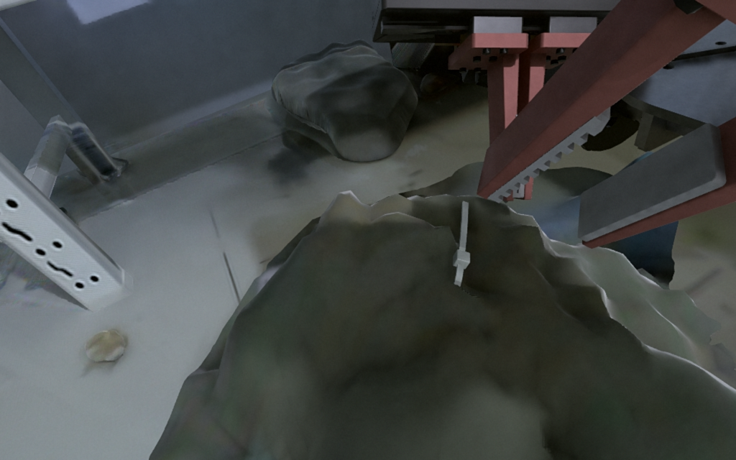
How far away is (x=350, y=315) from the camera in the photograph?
17.6 cm

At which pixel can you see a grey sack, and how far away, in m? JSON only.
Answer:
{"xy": [379, 98], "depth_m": 0.610}

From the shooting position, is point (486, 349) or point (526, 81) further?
point (526, 81)

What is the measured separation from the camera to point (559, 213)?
0.300 metres

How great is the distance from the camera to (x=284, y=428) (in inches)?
8.61

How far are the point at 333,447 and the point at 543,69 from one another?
0.217 m

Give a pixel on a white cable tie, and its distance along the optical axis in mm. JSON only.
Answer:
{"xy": [458, 259], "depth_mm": 166}

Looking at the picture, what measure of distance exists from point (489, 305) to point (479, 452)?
0.183 ft

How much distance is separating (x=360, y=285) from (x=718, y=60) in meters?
0.391

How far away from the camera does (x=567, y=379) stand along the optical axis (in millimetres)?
144

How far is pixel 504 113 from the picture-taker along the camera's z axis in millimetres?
184

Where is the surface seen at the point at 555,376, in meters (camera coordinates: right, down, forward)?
(0.071, 0.056, 0.144)

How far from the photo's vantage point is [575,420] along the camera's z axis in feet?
0.481

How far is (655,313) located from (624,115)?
319 mm

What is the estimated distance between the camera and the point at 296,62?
30.60 inches

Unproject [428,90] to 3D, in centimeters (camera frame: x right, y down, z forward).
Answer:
(11.0, -25.6, 70.1)

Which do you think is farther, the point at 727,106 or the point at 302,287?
the point at 727,106

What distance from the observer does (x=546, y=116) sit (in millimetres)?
91
